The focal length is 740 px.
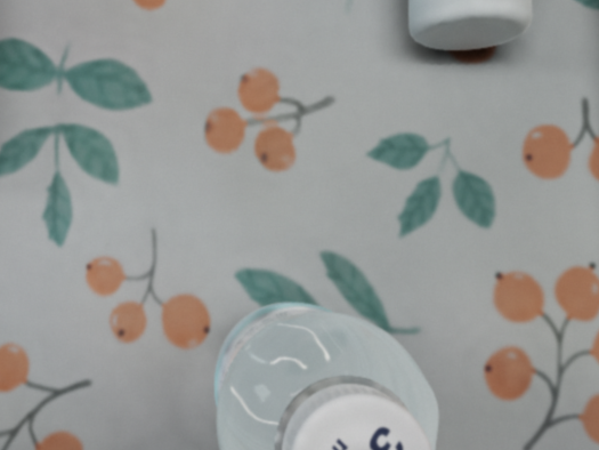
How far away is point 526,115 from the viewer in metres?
0.337

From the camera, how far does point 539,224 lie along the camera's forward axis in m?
0.333

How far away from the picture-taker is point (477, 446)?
0.323 meters

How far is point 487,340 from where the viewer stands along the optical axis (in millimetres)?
327

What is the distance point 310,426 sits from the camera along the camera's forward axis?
0.496 ft

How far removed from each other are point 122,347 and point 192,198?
0.229ft

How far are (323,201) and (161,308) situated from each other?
8.3 cm

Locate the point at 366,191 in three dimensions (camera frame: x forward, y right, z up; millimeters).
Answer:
(326, 28, 15)

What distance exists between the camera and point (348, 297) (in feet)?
1.055

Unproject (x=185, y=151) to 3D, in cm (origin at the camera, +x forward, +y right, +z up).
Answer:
(31.9, -5.0, 3.2)

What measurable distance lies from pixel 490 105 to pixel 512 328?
9.6 centimetres

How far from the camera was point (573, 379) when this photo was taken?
0.329 metres

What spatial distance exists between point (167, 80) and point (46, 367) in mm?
133

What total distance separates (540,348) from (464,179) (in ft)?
0.254

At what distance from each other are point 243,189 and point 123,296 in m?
0.069

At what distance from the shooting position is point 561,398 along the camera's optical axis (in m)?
0.328

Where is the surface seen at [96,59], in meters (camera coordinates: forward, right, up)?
(0.318, -0.089, 0.073)

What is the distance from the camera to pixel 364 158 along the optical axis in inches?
12.88
